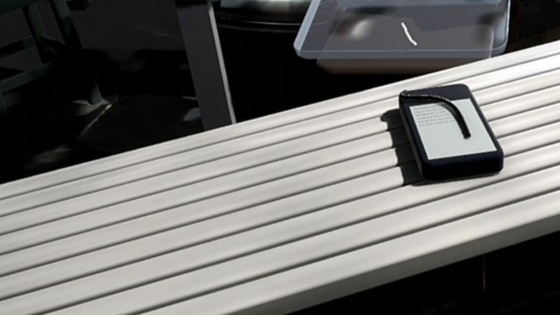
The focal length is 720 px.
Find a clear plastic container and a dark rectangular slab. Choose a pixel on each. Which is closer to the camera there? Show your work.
Clear plastic container: pixel (428, 1), depth ≈ 101.1 cm
Dark rectangular slab: pixel (465, 137), depth ≈ 65.7 cm
Comparison: 65.7 < 101.1
Closer: dark rectangular slab
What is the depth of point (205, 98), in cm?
102.2
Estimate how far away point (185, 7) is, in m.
0.952
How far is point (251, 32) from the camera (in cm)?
130.9
